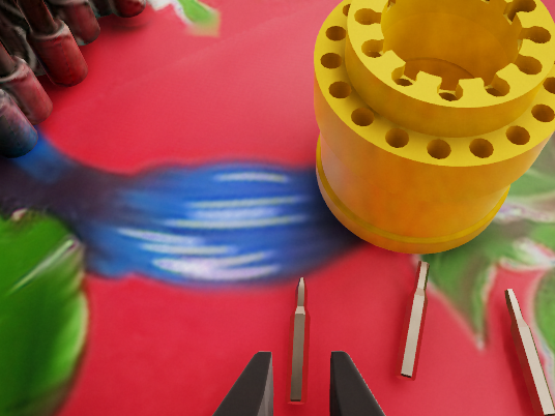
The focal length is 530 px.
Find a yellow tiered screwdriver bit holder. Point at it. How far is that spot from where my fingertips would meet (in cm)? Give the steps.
Where the fingertips would meet: at (301, 375), depth ≈ 10.6 cm
Yellow tiered screwdriver bit holder: at (439, 47), depth ≈ 11.9 cm
Forward = object depth - fingertip depth = 11.9 - 10.6 = 1.3 cm
Right of the fingertips ≈ 3.1 cm
Down from the fingertips ≈ -6.9 cm
Distance = √(forward² + right² + down²) = √(1.3² + 3.1² + (-6.9)²) = 7.7 cm
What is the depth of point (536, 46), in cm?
9.5
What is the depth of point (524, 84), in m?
0.090
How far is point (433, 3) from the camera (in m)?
0.109
